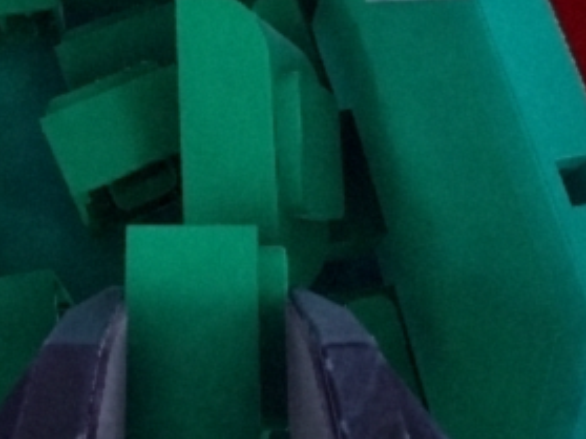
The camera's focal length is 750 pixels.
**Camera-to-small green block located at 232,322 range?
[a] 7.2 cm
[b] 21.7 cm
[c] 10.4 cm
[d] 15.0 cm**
c

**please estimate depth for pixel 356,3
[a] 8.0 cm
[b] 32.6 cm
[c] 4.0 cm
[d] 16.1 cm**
d

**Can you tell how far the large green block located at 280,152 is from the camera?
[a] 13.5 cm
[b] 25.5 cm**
a

